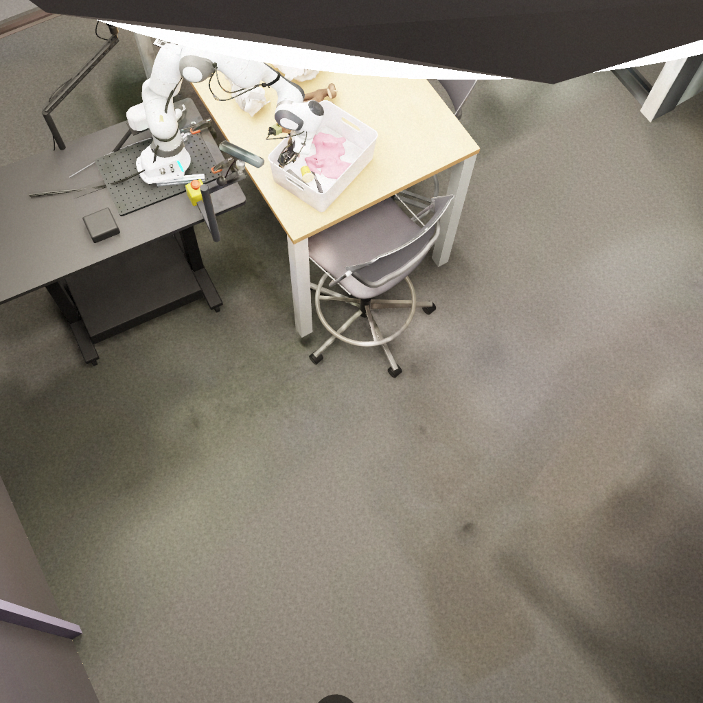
Find the distance between the chair at <379, 260> and the camera. ~10.6ft.
Compute the depth of pixel <507, 211> in camera coordinates. ~15.0ft.
Going by depth from the camera, is pixel <399, 224> the nearer one relative to pixel <502, 259>? Yes.
Measure the straight-line distance from pixel <117, 324> to the chair at <379, 260>. ~4.9ft.
